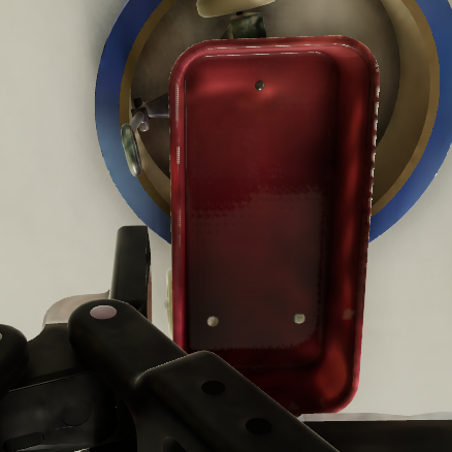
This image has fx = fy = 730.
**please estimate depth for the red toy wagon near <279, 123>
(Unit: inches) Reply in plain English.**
7.5 inches, roughly.

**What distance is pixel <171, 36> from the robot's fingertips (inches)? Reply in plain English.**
Roughly 2.9 inches.

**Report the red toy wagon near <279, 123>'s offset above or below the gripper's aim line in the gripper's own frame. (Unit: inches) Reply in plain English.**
0.8 inches up relative to the gripper axis.

